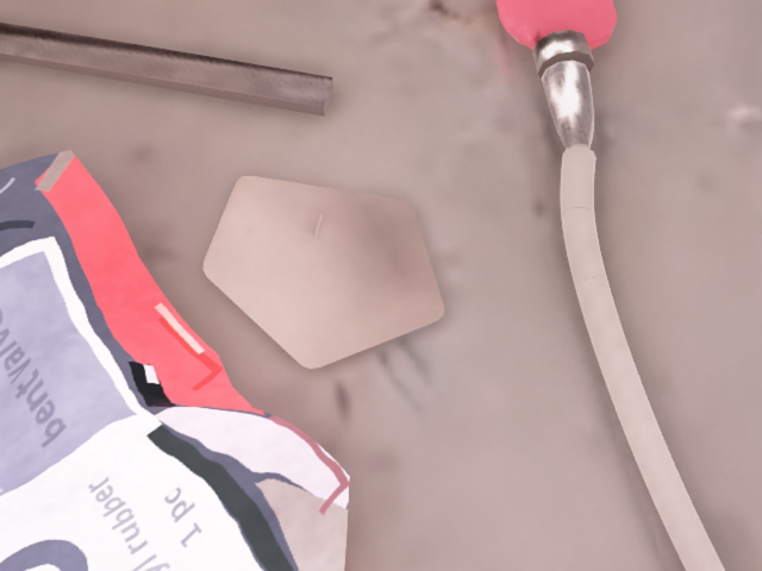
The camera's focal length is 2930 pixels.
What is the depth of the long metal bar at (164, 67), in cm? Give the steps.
Real size ≈ 1.8 cm
Opposite edges: (161, 87), (167, 50)
Apparent size = sqrt((167 - 161)^2 + (87 - 50)^2) = 37 px
Depth = focal length * real size / apparent size = 2930 * 1.8 / 37 = 142.5 cm
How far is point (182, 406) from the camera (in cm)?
121.8
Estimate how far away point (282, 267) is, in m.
1.280
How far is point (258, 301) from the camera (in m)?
1.274
